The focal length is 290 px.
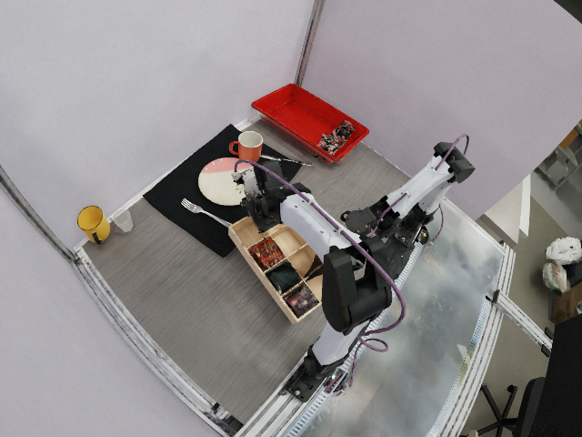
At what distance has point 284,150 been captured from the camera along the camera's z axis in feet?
3.64

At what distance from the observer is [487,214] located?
3.823 feet

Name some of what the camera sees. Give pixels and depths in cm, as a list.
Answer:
- translucent small cup [124,218]: 80.2 cm
- patterned cloth [330,145]: 115.0 cm
- orange mug [250,153]: 97.5 cm
- black cloth [201,225]: 86.7 cm
- red plastic bin [275,106]: 123.8 cm
- dark green rolled tie [289,277]: 72.6 cm

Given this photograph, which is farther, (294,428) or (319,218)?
(294,428)

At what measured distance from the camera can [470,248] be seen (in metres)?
1.03

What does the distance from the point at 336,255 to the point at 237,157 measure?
759 millimetres

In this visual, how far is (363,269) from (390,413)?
46.1 centimetres

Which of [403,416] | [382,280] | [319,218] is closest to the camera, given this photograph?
[382,280]

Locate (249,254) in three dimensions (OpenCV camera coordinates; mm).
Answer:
(-107, 93, 740)

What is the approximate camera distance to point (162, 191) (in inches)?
35.59

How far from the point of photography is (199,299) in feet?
2.46

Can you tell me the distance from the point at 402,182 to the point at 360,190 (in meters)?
0.22

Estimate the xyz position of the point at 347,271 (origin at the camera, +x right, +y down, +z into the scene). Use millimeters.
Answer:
(76, 71, 376)

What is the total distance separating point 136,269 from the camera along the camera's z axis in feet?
2.47

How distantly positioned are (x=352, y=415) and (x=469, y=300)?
0.60 meters

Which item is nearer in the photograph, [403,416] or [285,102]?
[403,416]

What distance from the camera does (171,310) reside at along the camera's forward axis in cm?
71.6

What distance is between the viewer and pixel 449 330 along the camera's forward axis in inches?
32.46
